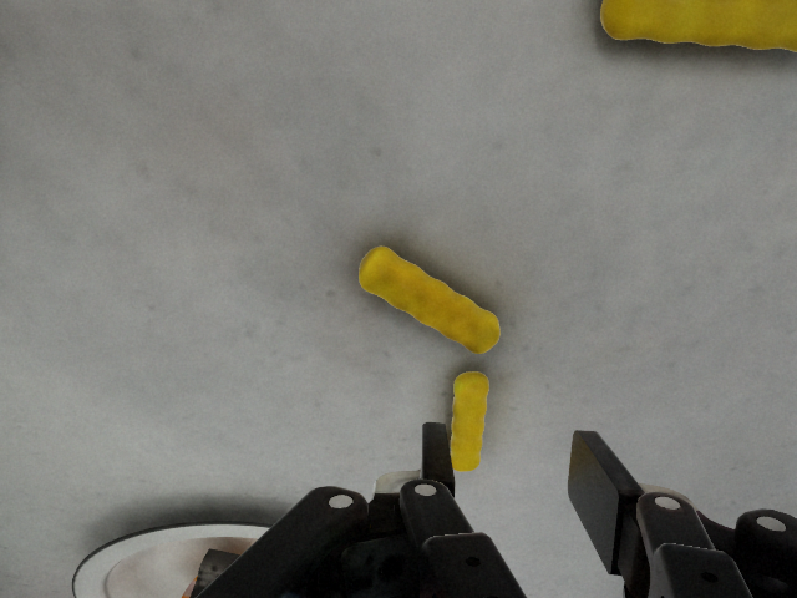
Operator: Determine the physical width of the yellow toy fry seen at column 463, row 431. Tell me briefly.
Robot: Close to 1.2 centimetres.
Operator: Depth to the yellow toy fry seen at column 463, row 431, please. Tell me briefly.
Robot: Maybe 21.1 centimetres.
